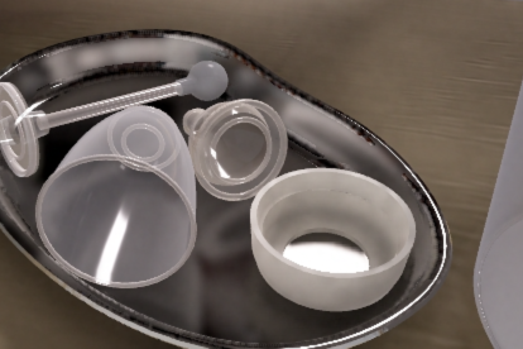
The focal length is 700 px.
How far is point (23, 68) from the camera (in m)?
0.300
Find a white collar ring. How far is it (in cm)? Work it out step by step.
Location: (388, 240)
Endpoints: (251, 239), (414, 239)
Apparent span = 414 - 251 = 163 px
True span ≈ 4.9 cm
Depth = focal length * true span / apparent span = 700 * 4.9 / 163 = 21.0 cm
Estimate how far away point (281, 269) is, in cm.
20.4
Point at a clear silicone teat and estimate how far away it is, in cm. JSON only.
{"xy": [254, 153], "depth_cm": 26.7}
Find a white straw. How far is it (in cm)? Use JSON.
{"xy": [18, 138], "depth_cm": 25.3}
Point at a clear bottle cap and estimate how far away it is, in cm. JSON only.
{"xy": [139, 187], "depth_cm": 25.4}
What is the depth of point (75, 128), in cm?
29.0
